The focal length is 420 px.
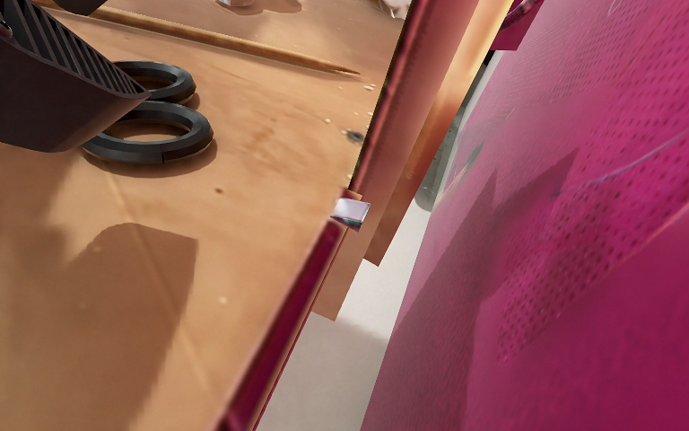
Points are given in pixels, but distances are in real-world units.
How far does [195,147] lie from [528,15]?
0.882 ft

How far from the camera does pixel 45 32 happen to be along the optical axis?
0.323ft

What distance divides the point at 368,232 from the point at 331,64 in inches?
4.17

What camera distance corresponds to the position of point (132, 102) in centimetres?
11.9

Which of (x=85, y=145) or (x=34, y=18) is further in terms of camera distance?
(x=85, y=145)

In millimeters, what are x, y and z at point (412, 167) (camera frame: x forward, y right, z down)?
(224, 36, -25)

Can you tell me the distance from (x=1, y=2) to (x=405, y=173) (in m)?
0.17

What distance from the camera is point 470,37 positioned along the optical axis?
0.17 meters

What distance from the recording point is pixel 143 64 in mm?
188

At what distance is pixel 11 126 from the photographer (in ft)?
0.33

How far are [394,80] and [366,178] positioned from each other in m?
0.04

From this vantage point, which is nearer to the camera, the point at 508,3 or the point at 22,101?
the point at 22,101

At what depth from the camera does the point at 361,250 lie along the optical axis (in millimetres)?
200

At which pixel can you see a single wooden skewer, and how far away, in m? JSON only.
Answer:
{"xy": [108, 13], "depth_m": 0.220}

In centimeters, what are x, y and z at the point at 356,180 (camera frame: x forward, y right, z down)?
(17.3, 0.5, -1.4)

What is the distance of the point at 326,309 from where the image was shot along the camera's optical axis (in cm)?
24.2

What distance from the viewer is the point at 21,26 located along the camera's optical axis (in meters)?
0.09

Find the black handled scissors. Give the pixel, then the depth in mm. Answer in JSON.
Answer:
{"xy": [161, 109], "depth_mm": 171}
